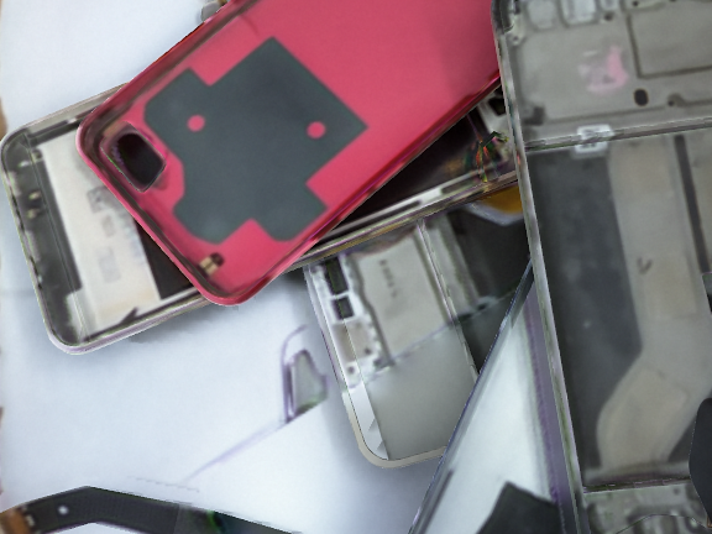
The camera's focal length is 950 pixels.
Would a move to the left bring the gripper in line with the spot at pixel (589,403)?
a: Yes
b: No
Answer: b
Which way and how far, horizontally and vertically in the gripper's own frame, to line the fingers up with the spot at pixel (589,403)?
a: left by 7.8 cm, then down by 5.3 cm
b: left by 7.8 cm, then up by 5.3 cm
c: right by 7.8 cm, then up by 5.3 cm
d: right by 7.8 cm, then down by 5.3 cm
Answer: d
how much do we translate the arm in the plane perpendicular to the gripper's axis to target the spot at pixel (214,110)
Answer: Left by 1.8 cm, then up by 0.9 cm.
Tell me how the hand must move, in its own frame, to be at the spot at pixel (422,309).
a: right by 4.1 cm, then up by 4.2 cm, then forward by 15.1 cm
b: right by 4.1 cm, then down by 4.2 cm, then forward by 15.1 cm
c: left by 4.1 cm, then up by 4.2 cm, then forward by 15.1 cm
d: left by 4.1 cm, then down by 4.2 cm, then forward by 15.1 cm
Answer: b
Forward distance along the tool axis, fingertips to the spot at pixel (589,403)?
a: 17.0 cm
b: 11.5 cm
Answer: b
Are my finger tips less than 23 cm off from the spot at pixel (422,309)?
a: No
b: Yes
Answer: b
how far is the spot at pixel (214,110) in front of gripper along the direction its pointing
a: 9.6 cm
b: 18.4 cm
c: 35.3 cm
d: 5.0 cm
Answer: b
